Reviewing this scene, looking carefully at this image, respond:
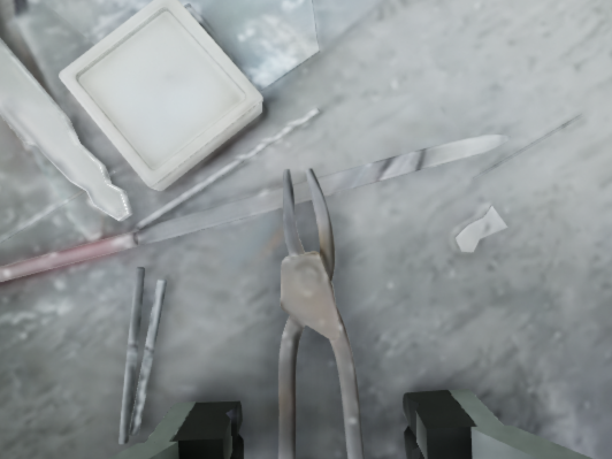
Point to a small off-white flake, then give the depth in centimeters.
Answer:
[479,227], 8.2 centimeters

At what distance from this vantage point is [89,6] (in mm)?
82

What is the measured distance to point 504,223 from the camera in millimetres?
82

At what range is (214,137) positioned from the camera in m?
0.075

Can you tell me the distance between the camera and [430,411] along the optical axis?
7.2 cm

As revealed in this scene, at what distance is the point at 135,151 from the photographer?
0.246ft

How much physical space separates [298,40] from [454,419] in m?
0.087

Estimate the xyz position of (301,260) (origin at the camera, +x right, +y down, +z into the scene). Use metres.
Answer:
(-0.001, 0.007, 0.078)

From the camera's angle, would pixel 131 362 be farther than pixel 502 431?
Yes

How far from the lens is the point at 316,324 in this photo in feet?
0.255

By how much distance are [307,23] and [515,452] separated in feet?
0.307

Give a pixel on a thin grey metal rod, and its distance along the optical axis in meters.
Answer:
(138, 408), 0.084 meters

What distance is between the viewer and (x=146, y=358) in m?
0.084

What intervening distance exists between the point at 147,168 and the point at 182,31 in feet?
0.098

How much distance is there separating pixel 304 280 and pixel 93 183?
2.05 inches

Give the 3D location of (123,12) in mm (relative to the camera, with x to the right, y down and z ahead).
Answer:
(-42, -50, 82)

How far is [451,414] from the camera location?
7.1 cm
